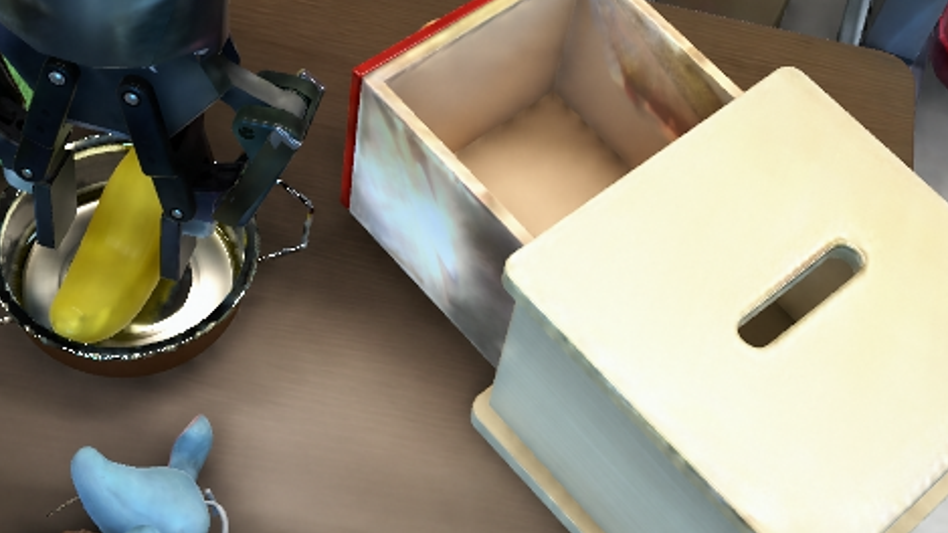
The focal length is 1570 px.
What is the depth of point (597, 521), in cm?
58.7
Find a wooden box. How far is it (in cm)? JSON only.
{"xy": [813, 408], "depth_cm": 51.2}
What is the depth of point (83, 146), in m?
0.610
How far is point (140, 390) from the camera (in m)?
0.595
